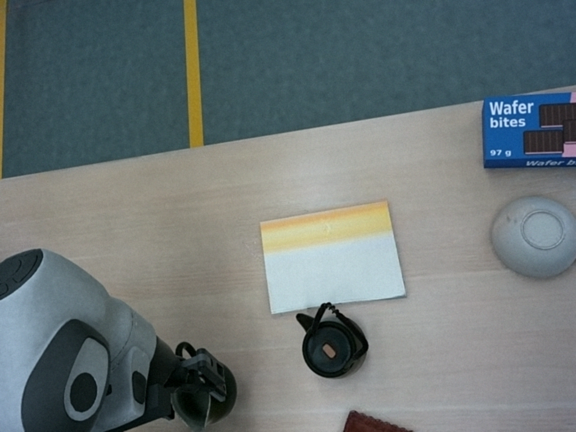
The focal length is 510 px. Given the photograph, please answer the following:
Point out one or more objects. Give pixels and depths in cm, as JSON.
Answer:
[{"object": "black teapot", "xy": [313, 326], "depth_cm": 69.8}]

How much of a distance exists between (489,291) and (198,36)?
168.8cm

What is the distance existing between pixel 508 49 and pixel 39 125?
1887 mm

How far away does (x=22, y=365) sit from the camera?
0.413 m

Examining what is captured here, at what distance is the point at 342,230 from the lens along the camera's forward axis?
79.5 cm

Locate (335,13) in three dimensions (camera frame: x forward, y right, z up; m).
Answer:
(1.893, 0.178, 0.760)

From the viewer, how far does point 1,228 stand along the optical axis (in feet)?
3.231

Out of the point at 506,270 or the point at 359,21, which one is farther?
the point at 359,21

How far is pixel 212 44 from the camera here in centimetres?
201.7

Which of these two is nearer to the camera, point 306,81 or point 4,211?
point 4,211

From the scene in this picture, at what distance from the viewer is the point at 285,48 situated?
6.313 feet

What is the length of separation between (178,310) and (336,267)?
0.918 ft

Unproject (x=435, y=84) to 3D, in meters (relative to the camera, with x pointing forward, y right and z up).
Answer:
(1.740, 0.507, 0.452)

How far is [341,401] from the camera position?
75.4cm

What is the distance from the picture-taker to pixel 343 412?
0.750m

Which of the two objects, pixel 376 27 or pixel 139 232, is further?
pixel 376 27

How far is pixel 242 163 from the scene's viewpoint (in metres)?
0.868

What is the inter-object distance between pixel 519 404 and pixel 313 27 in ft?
5.163
